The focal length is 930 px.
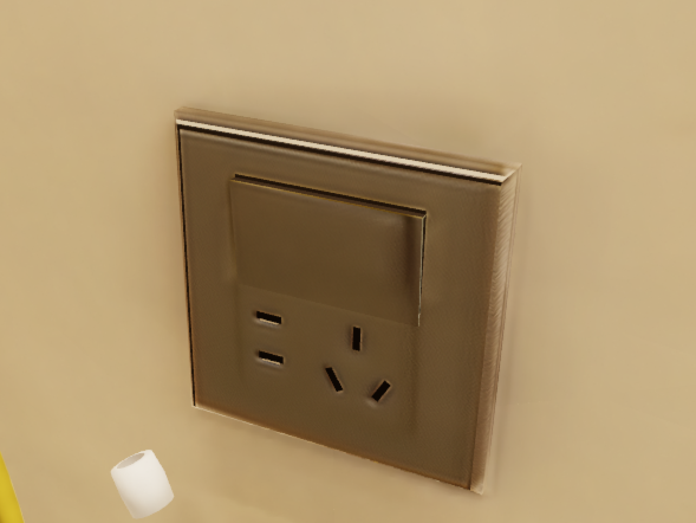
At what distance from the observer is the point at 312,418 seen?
26.1cm

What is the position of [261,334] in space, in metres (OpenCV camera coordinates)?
(-0.024, 0.020, 0.256)

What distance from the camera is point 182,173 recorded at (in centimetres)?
24.6

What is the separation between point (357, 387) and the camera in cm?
25.0

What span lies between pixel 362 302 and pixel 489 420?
1.77 inches

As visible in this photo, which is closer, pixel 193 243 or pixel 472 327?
pixel 472 327

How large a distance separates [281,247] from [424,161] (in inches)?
1.84

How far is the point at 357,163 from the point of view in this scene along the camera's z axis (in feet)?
0.73

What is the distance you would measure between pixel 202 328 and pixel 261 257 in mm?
34

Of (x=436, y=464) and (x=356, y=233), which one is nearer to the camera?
(x=356, y=233)

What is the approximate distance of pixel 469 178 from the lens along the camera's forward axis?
0.21m

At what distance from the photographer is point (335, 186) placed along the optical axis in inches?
8.98

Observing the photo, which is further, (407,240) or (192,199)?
(192,199)

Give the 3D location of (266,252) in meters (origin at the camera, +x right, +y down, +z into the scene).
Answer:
(-0.021, -0.002, 0.243)

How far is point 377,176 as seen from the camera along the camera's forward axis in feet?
0.73

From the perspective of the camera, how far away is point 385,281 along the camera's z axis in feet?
0.76

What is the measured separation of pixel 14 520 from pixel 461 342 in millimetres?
115
